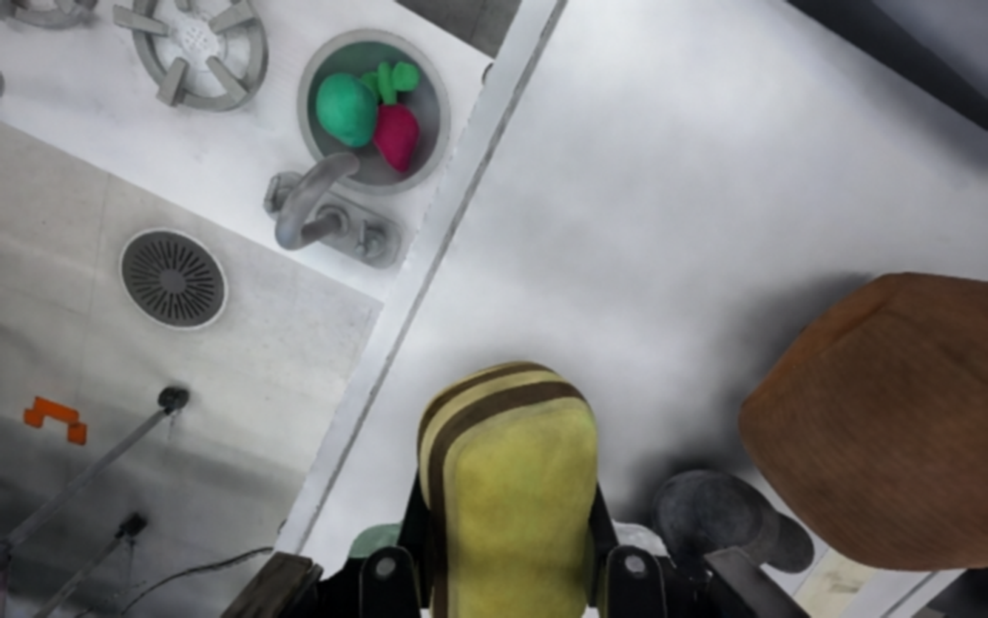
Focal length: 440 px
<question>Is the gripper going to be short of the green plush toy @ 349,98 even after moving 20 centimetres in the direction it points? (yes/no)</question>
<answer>yes</answer>
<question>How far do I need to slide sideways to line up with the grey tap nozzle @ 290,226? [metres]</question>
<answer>That's 0.168 metres to the left.</answer>
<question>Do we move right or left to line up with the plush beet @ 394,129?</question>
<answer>The answer is left.</answer>
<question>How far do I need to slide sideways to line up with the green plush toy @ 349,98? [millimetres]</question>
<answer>Should be 152 millimetres to the left.</answer>
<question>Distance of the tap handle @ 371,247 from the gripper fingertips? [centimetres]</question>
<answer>My estimate: 37.5 centimetres.</answer>
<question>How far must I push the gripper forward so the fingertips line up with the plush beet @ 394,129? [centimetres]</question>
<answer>Looks like 40.6 centimetres.</answer>
